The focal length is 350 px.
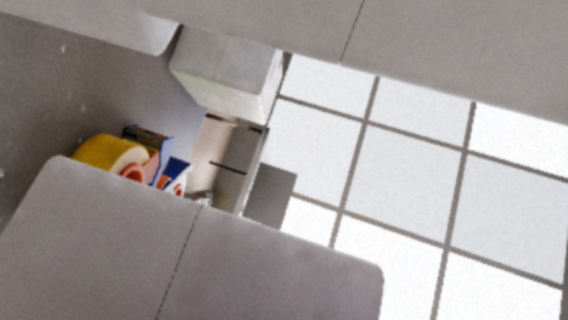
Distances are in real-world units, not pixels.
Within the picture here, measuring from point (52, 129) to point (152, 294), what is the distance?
0.259 metres

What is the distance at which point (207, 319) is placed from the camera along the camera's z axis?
126 mm

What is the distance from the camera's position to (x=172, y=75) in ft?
1.767

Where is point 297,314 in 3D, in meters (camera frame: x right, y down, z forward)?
(0.002, 0.055, 0.131)

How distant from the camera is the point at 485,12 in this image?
90 millimetres

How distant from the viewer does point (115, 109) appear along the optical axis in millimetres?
399

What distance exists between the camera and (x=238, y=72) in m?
0.508

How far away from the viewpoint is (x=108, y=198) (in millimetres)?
137

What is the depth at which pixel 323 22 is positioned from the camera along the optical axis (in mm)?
103

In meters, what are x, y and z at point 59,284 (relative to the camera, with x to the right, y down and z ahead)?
(-0.088, 0.048, 0.122)

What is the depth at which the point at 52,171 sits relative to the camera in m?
0.138

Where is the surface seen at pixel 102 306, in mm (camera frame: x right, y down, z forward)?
(-70, 54, 122)

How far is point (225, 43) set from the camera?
0.512 m
